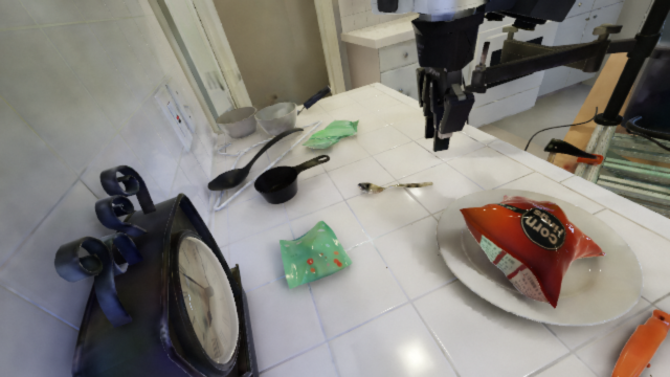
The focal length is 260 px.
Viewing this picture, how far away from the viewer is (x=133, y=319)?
0.164 metres

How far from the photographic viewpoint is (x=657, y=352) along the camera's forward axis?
24.9 centimetres

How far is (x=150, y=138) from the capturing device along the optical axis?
0.399 m

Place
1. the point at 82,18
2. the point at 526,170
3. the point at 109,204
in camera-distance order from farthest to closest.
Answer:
the point at 526,170, the point at 82,18, the point at 109,204

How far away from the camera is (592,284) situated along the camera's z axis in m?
0.292

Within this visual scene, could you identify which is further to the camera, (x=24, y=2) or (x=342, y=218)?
(x=342, y=218)

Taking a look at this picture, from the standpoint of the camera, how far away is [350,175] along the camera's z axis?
564 mm

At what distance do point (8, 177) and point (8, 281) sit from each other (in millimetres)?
69

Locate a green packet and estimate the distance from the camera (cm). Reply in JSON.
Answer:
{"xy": [304, 267], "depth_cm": 37.2}

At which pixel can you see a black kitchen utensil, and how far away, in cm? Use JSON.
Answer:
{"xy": [268, 187], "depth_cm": 56.6}

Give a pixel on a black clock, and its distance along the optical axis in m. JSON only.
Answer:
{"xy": [135, 302], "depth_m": 0.172}

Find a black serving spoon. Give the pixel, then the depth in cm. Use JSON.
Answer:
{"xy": [239, 177], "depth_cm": 62.0}

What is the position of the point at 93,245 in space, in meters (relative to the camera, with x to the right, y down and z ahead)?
(-0.147, 0.035, 0.161)

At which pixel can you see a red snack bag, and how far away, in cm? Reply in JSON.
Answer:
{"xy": [514, 233], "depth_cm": 29.1}

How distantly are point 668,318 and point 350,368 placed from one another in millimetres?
321

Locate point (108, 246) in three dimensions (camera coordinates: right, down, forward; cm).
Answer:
(-14.4, 3.7, 16.8)

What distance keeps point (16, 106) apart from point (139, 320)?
0.620ft

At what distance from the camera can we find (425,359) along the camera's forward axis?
0.278 meters

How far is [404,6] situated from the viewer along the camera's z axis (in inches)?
11.72

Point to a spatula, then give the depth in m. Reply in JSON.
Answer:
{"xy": [639, 342], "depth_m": 0.246}

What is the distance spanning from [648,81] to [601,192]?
491mm

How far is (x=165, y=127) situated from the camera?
0.478 metres

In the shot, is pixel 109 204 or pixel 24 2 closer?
pixel 109 204
